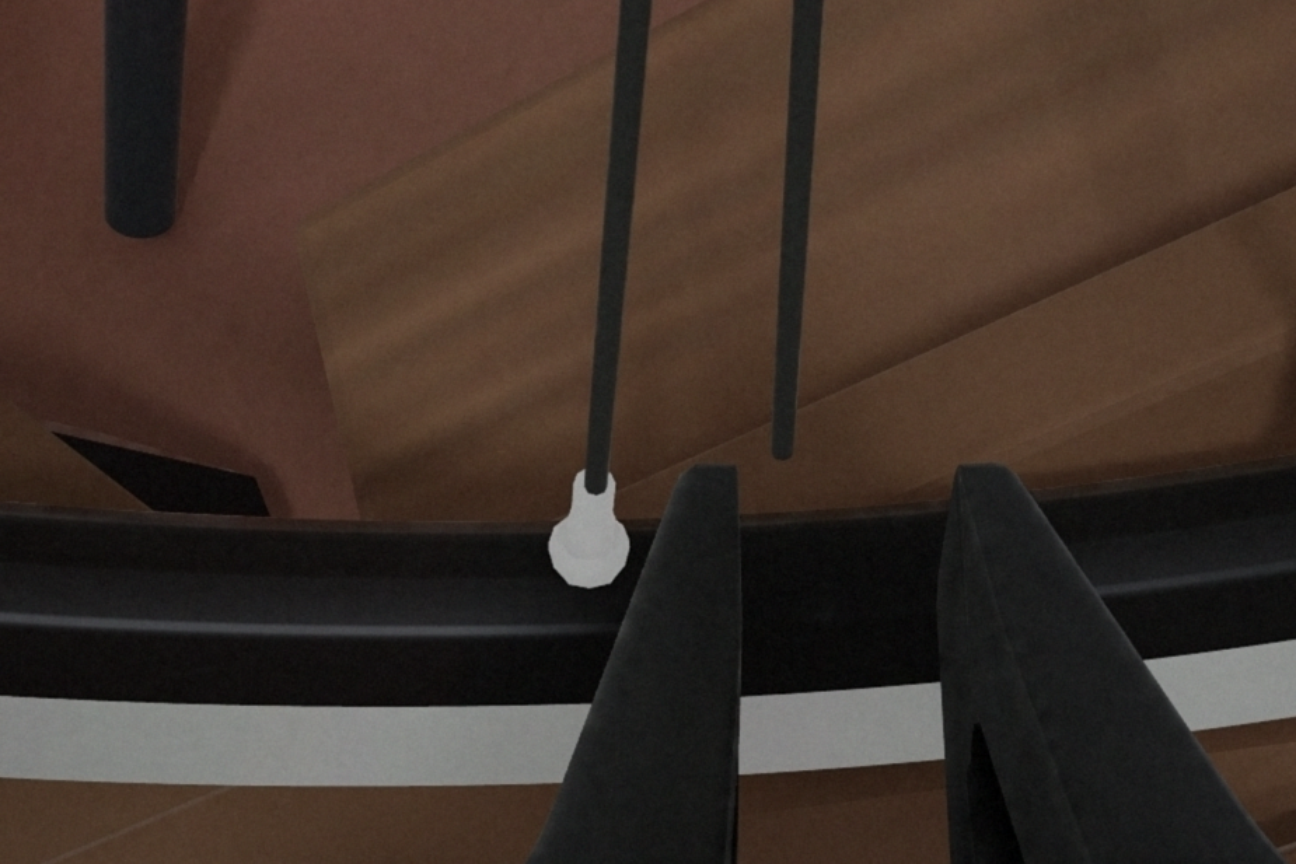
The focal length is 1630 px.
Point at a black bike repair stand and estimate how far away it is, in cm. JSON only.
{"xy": [145, 101], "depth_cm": 66.9}
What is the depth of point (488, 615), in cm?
13.7
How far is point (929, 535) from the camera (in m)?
0.14
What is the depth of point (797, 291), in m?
0.12
